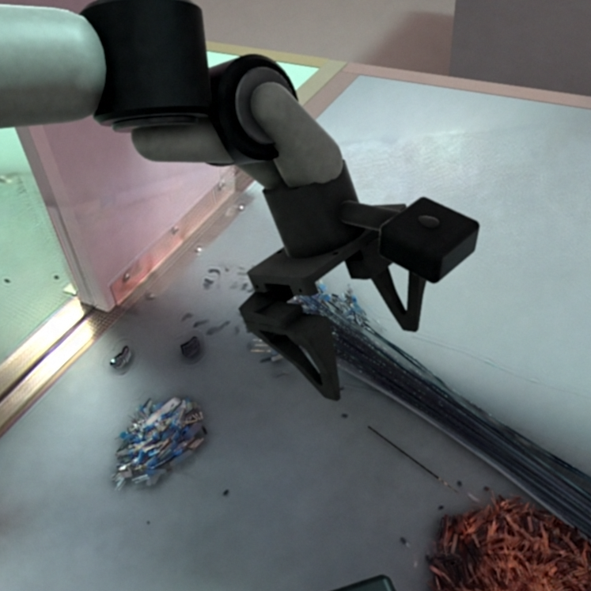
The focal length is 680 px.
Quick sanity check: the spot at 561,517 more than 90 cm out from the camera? No.
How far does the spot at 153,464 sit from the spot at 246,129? 28.7 cm.
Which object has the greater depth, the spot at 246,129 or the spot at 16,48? The spot at 246,129.
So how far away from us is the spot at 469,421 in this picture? 52.6 cm.
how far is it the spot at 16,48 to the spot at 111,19 4.8 cm.
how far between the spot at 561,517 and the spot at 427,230 24.4 cm.
